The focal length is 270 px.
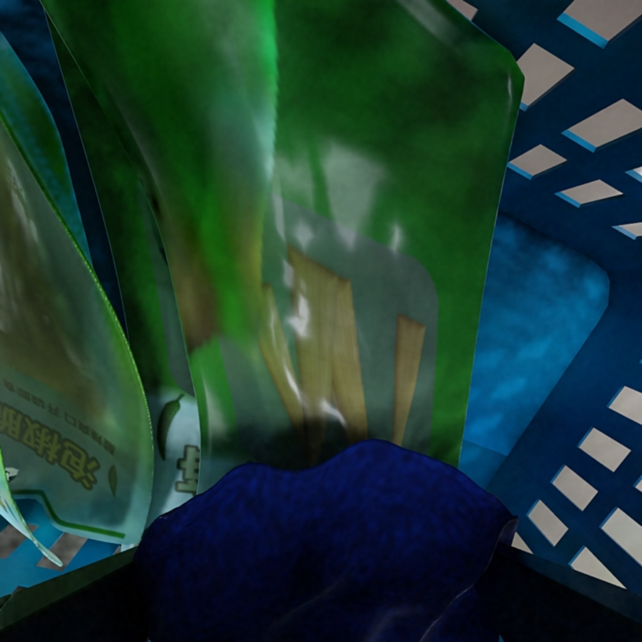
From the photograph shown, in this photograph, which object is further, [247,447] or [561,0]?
[247,447]

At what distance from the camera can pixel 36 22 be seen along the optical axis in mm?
102

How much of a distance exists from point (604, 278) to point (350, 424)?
0.142 meters

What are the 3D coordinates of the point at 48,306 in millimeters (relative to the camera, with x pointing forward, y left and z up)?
(98, 100, 5)

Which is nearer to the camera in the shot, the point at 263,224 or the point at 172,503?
the point at 263,224

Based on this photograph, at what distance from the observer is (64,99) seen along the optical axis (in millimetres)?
108

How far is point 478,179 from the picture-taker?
0.071 m

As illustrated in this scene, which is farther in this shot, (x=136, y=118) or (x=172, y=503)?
(x=172, y=503)

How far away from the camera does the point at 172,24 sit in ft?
0.190

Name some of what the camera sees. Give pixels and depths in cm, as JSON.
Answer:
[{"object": "green snack packet", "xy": [6, 508], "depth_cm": 9.9}]

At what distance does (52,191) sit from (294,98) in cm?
6.5

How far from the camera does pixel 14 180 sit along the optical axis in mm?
89

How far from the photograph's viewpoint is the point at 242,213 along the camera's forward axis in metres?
0.073

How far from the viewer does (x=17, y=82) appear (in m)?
0.068

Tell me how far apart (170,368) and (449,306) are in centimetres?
12.1

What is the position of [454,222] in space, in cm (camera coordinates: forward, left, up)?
(7.7, -3.8, 2.8)

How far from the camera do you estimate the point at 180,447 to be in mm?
129

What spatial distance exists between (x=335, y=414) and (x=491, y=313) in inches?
3.76
